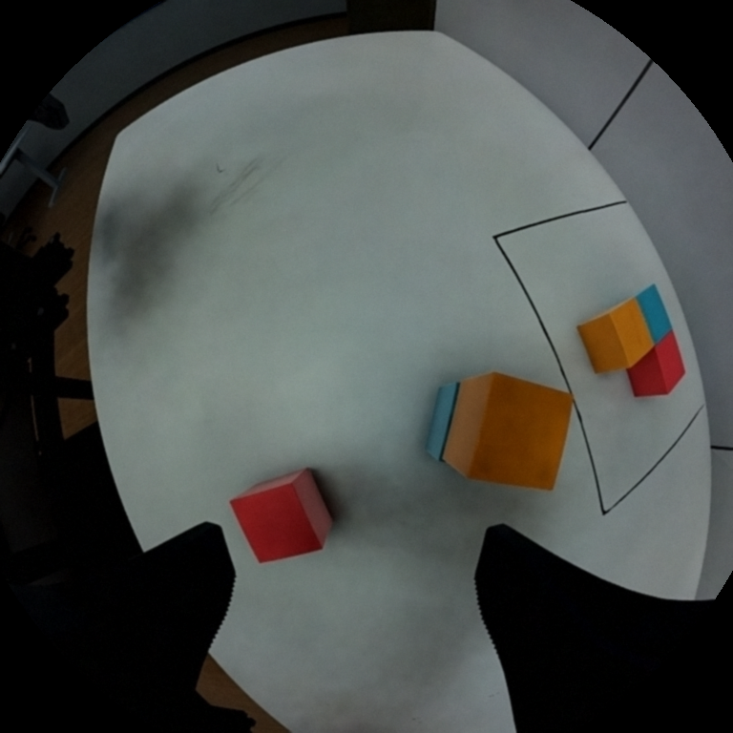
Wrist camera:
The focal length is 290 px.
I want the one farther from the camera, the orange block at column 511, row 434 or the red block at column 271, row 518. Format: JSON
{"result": "red block"}
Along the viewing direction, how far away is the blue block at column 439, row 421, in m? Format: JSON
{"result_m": 0.153}
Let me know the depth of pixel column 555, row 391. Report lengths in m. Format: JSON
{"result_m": 0.096}
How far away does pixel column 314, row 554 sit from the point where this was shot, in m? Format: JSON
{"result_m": 0.165}
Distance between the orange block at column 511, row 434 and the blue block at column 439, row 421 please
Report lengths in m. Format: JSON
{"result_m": 0.060}
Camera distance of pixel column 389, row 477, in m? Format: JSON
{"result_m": 0.171}
